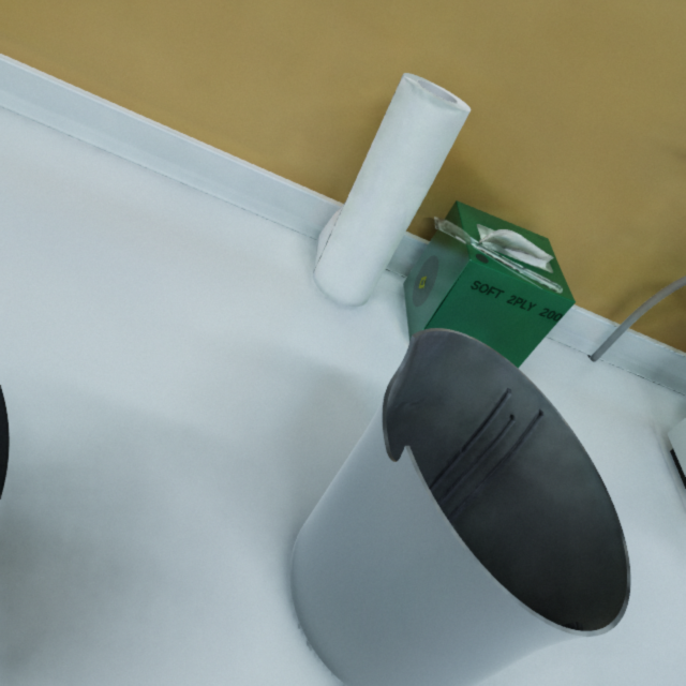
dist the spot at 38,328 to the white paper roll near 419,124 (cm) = 33.5
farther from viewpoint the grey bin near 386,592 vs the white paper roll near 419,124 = white paper roll
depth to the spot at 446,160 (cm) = 65.8
